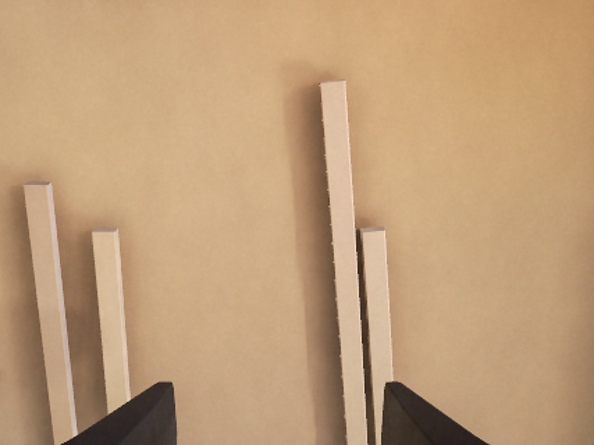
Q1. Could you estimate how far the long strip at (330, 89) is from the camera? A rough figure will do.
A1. Roughly 6 inches.

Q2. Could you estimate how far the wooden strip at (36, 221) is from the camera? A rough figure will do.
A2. Roughly 6 inches.

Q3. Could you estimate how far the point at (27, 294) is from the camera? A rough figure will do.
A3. Roughly 6 inches.

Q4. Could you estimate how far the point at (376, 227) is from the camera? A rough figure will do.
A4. Roughly 6 inches.

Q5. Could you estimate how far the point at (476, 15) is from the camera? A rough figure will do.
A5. Roughly 6 inches.

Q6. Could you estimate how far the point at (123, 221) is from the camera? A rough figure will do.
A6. Roughly 6 inches.

